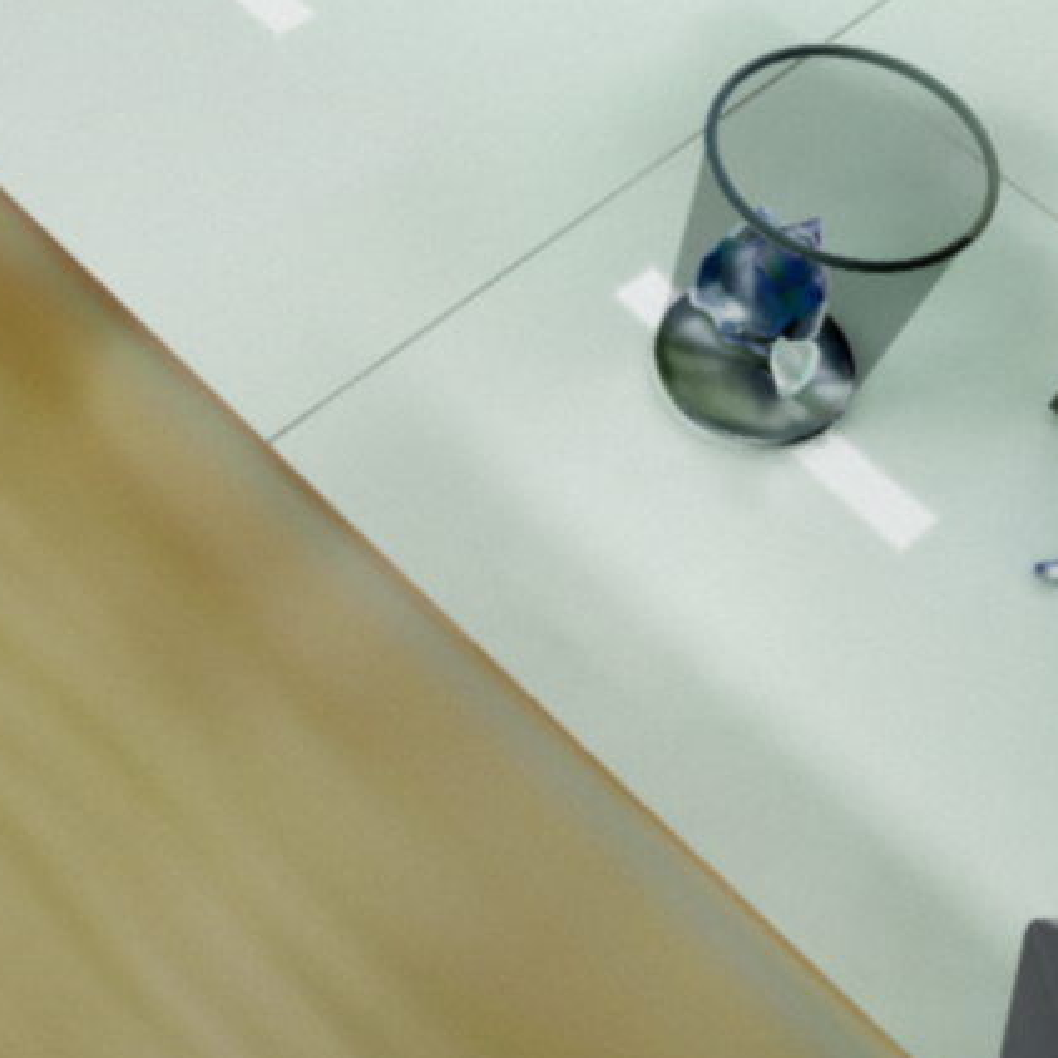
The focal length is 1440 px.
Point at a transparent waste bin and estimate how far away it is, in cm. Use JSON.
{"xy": [896, 151], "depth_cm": 121.8}
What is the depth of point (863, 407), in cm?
134.8
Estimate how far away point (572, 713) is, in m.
1.19
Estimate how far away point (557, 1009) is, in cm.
33.9
